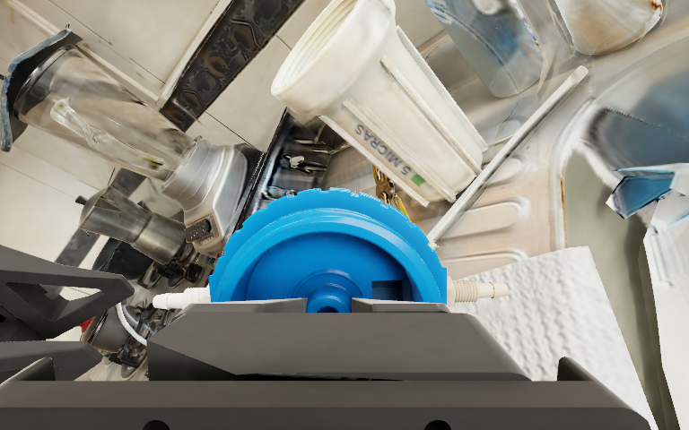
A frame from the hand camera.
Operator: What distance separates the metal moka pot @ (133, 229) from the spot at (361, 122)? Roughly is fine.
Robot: 76 cm
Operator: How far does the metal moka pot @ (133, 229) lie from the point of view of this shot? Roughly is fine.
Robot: 80 cm
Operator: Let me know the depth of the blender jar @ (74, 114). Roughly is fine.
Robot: 42 cm
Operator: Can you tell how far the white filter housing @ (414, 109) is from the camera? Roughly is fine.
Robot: 26 cm
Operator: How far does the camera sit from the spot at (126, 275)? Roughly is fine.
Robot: 97 cm
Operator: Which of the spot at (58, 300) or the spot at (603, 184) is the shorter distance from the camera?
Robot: the spot at (58, 300)
